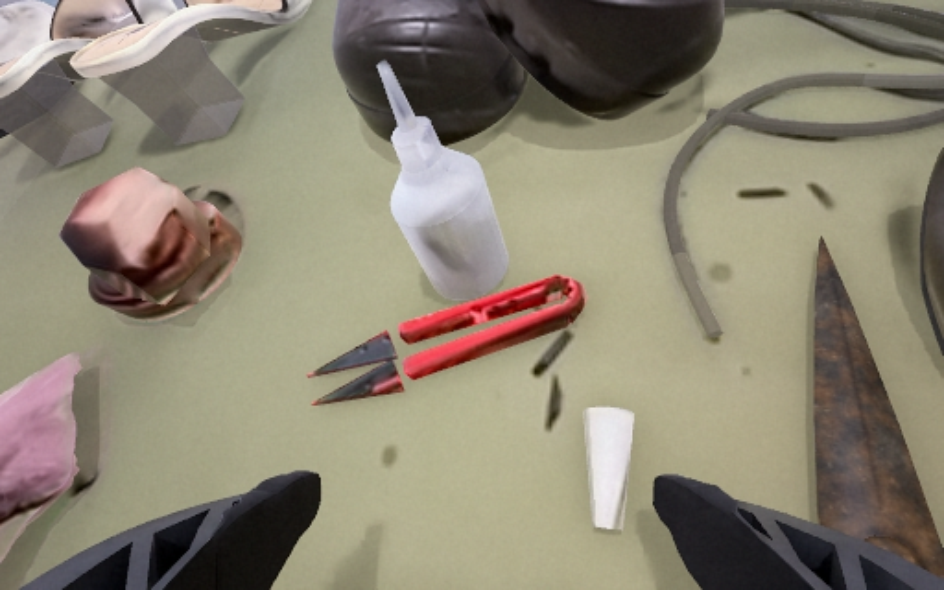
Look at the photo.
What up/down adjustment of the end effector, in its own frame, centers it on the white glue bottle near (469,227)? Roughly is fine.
It's 7 centimeters up.
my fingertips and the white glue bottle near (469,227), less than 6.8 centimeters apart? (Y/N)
N.
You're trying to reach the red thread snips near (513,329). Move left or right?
Right.
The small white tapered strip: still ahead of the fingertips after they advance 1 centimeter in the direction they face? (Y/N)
Y.
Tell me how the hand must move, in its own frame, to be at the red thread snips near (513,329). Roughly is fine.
Right 1 centimeter, up 3 centimeters, forward 7 centimeters.
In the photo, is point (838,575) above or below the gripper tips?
In the photo, point (838,575) is below the gripper tips.
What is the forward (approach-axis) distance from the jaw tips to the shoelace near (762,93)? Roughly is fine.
11 centimeters.
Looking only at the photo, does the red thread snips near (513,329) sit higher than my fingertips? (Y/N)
Y.
